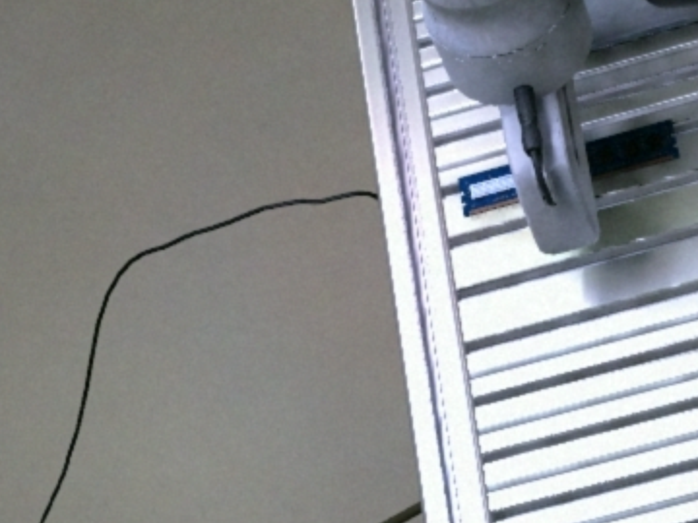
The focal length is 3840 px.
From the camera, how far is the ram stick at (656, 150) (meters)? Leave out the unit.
2.27
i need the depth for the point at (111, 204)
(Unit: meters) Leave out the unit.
3.47
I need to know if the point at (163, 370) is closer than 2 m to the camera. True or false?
false
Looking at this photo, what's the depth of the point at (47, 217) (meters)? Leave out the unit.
3.48
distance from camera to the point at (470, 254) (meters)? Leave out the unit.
2.27
